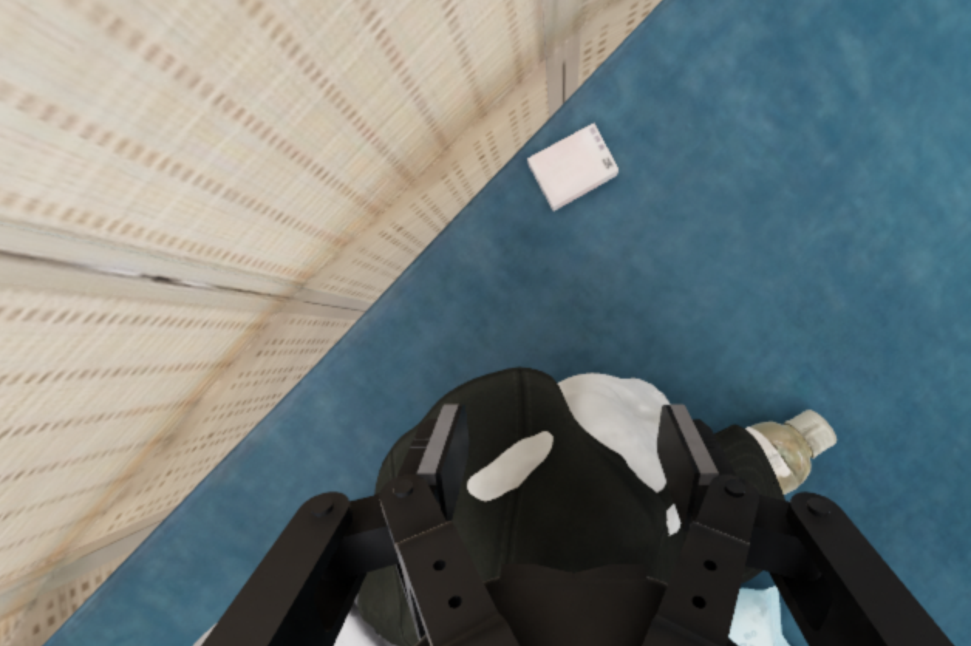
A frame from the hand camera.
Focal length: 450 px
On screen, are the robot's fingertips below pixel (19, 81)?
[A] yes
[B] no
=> A
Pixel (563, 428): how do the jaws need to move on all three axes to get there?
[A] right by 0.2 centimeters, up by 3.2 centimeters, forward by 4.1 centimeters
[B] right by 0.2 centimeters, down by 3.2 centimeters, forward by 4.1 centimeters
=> B
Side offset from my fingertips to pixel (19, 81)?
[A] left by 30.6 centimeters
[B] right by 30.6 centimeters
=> A
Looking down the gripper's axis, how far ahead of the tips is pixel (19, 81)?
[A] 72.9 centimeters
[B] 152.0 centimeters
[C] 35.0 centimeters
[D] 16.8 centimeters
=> D
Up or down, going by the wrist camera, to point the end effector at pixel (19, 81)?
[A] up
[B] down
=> A
